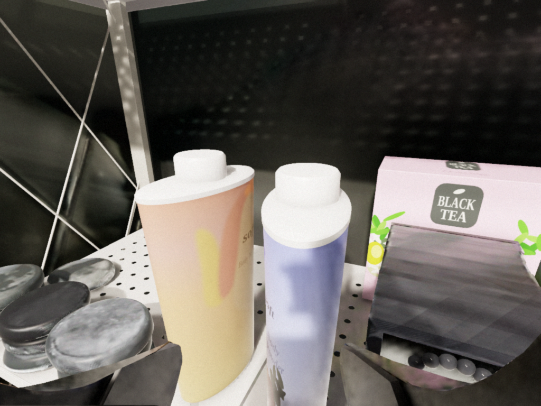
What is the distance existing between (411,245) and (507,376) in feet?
0.900

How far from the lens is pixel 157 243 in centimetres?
20.6

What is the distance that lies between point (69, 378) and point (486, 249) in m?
0.327

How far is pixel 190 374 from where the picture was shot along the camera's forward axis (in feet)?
0.827

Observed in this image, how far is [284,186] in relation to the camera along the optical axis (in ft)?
0.570

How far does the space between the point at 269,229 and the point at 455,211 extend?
0.816ft

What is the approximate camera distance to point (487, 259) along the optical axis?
27.1cm

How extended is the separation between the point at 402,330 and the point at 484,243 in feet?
0.527

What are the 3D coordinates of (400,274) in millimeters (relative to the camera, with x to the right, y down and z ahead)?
(106, 58, 251)

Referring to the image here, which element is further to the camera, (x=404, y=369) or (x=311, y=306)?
(x=311, y=306)

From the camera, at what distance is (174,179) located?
22.5cm

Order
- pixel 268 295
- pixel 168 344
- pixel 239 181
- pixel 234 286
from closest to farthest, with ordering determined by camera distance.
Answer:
pixel 168 344 → pixel 268 295 → pixel 239 181 → pixel 234 286

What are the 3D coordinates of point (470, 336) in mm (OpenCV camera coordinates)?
(123, 82, 188)

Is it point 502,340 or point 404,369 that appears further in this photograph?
point 502,340

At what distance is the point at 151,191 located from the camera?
0.200 meters

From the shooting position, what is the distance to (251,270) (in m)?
0.280

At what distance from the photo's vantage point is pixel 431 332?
19.2cm
